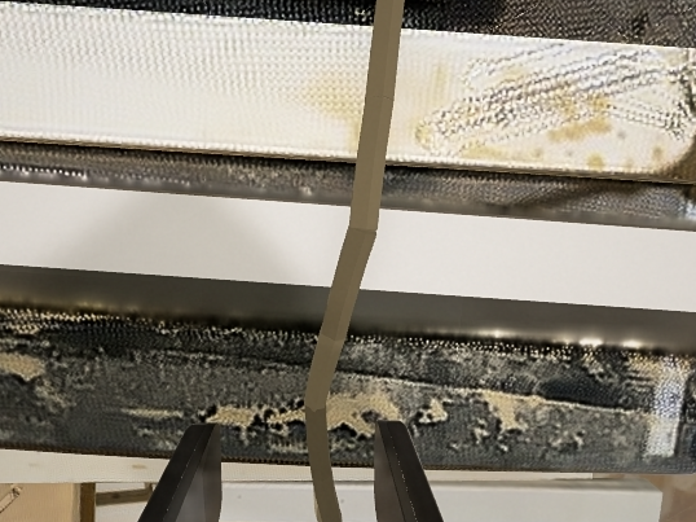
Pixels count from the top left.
Estimate the sideways and vertical offset of the long white strip at x=184, y=229 from the gripper's line of sight.
4.3cm left / 4.5cm up

Estimate the sideways and vertical offset of the brown cord at x=349, y=259 from the gripper's line of sight.
1.5cm right / 3.8cm up

Estimate the sideways and vertical offset of pixel x=595, y=242 from the gripper's line of sight.
10.6cm right / 4.0cm up

Estimate the sideways and vertical offset of pixel x=184, y=273 from the gripper's line of sight.
4.3cm left / 2.9cm up

Estimate the sideways and vertical offset of pixel x=194, y=220 from the gripper's line of sight.
3.9cm left / 4.9cm up

How much more forward travel do the fingers need to be level with the long white strip at x=184, y=229?
4.6cm

